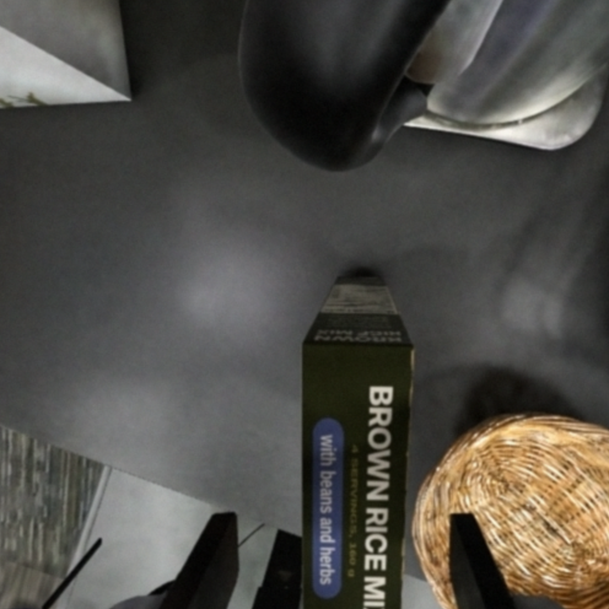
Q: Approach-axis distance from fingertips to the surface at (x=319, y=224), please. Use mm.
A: 170
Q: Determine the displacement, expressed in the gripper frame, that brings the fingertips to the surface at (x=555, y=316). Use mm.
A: 138 to the right / 37 up / 172 forward
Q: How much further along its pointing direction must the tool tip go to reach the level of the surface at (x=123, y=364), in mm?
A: 173
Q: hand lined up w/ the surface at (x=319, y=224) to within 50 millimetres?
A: no
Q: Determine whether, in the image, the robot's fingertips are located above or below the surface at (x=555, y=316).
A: below
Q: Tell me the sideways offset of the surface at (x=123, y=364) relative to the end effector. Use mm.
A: 162 to the left
